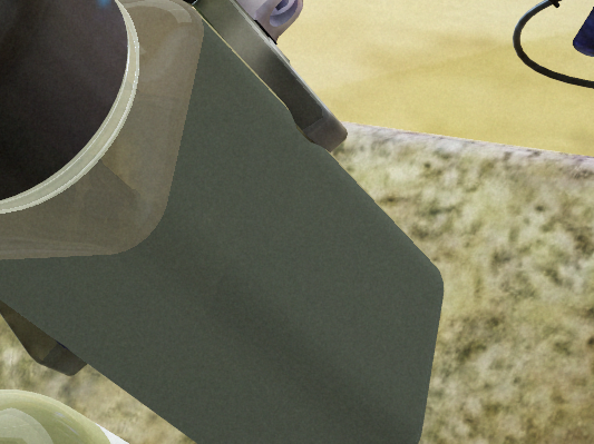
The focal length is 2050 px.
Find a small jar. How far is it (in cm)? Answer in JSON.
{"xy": [216, 180], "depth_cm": 37.2}
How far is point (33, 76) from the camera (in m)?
0.332
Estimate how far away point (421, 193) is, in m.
0.894
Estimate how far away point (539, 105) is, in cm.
200.5
